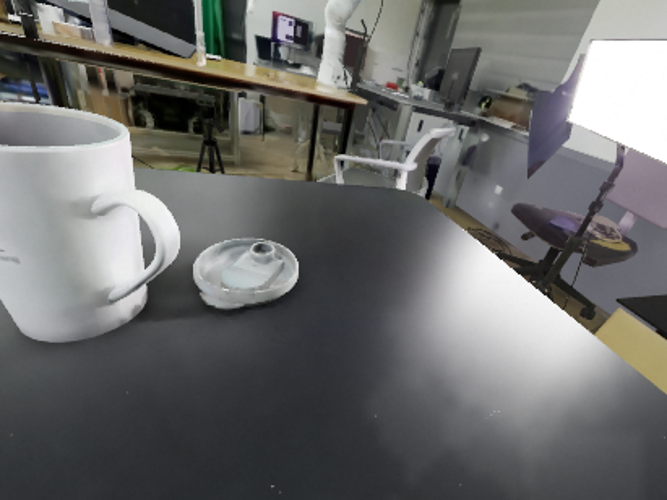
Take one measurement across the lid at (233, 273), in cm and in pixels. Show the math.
Physical size ≈ 8.7 cm
Opposite edges: (194, 279), (298, 264)
Apparent size = √((298 - 194)² + (279 - 264)²) = 105 px
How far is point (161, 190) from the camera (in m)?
0.41
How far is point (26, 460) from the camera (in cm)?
14.7
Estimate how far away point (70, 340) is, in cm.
20.1
